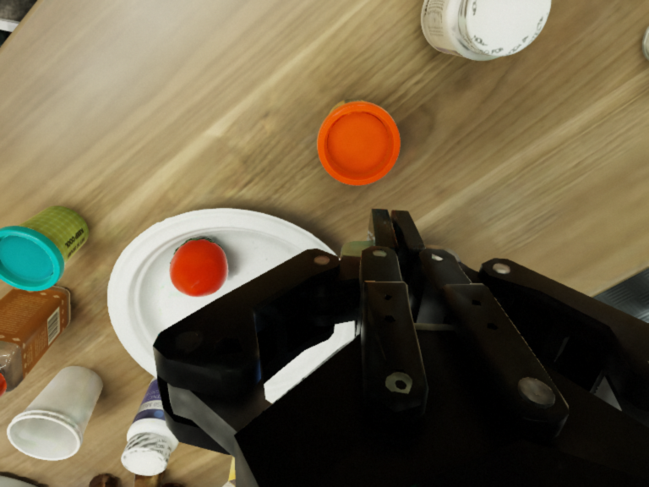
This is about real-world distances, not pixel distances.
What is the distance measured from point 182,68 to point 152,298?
20.0 cm

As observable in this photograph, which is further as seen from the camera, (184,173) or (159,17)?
(184,173)

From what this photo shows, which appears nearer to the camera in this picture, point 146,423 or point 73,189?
point 73,189

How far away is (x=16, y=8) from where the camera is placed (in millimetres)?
1172

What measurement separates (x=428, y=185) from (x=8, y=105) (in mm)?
311

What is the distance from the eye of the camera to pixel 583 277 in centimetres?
36.4

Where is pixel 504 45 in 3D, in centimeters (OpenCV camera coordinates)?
(8.7, -9.6, 19.6)

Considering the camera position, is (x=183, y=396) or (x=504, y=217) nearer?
(x=183, y=396)

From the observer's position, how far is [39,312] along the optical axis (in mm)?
328

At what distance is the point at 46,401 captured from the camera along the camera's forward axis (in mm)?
363

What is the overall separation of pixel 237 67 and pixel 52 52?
0.123 metres

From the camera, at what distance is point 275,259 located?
348 millimetres

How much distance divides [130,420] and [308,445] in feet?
1.521

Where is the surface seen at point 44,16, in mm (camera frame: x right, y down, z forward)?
(-180, -146, 260)

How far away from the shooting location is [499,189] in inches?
12.68

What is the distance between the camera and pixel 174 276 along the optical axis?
0.308 meters

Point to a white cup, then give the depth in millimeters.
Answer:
(60,399), 367 millimeters

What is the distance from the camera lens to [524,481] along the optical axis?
3.9 cm
